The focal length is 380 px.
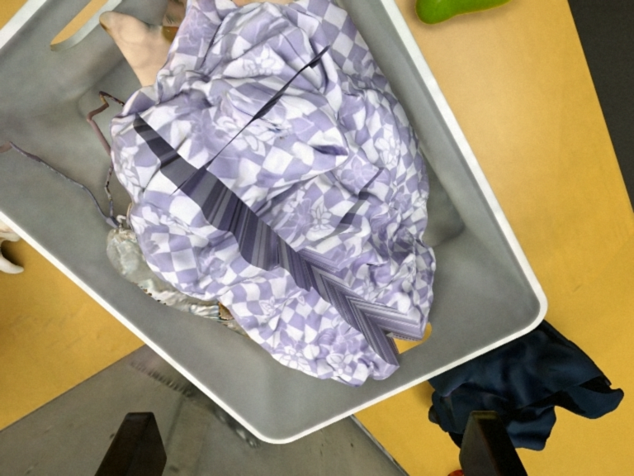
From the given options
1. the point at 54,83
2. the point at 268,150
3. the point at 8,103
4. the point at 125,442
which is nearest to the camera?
the point at 125,442

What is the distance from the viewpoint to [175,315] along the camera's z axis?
14.18 inches

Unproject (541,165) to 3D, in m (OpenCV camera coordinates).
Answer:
(0.246, -0.079, 0.421)

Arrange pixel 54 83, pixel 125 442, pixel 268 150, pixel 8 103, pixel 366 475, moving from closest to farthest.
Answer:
1. pixel 125 442
2. pixel 268 150
3. pixel 8 103
4. pixel 54 83
5. pixel 366 475

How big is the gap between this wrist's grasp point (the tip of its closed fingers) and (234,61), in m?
0.204

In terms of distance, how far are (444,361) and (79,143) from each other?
0.394 meters

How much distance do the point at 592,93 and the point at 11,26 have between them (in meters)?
0.481

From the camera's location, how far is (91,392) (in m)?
0.518

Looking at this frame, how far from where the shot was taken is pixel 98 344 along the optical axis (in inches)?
21.18

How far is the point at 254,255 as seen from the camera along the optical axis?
270 millimetres

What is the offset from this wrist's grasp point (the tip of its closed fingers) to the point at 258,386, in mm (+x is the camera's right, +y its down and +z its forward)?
(-61, 110, 291)

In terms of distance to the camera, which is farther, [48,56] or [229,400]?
[229,400]

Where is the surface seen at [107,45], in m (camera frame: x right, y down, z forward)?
(-0.172, -0.158, 0.315)

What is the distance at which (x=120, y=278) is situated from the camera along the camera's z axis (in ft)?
1.070

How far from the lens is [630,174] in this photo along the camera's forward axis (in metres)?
1.207

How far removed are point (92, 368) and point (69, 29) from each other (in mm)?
445

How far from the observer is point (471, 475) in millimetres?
103

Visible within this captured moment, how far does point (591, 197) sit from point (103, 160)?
53.0 cm

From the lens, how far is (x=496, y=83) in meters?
0.382

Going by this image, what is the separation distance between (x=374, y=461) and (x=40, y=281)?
550mm

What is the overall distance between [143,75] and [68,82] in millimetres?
78

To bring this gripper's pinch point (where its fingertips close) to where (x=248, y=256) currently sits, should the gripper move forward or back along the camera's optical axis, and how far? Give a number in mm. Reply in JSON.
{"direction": "forward", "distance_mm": 140}

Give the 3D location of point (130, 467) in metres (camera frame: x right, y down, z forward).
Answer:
(-0.044, 0.054, 0.091)

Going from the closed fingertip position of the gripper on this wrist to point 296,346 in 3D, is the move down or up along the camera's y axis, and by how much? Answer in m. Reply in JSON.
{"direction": "down", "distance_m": 0.047}

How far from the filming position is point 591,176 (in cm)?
42.7

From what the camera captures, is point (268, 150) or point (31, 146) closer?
point (268, 150)
